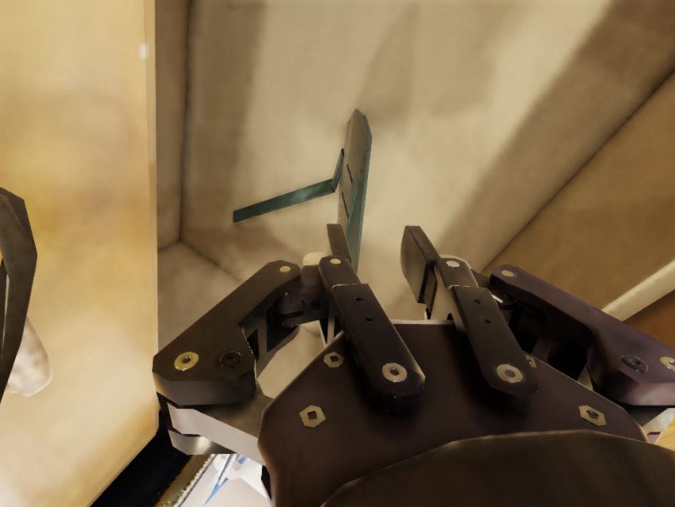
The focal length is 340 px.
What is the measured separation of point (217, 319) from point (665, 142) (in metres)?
0.242

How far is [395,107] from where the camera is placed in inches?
12.38

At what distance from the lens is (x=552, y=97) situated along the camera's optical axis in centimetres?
26.3

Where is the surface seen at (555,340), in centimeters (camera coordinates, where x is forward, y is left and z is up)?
(11.1, -6.9, -2.7)

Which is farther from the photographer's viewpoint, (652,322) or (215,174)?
(215,174)

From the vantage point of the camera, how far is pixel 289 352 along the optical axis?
1.641 feet

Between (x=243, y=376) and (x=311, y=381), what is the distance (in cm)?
1.5

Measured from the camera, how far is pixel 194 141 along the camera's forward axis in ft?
1.452

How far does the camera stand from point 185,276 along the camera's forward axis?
52.6 centimetres

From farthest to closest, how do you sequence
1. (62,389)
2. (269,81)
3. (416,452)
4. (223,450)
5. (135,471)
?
1. (135,471)
2. (269,81)
3. (62,389)
4. (223,450)
5. (416,452)

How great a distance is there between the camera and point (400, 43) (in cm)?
28.7

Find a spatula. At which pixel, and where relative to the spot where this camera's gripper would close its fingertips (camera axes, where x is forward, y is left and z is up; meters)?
(359, 140), offset (0.101, 0.000, 0.085)

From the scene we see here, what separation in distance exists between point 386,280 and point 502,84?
234 mm

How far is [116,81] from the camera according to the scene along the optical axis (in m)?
0.117

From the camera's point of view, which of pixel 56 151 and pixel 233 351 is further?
pixel 56 151

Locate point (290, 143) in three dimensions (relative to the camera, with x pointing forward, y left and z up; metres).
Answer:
(0.382, 0.054, 0.123)

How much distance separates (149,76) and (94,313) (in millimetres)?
123

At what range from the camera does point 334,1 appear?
0.956 ft
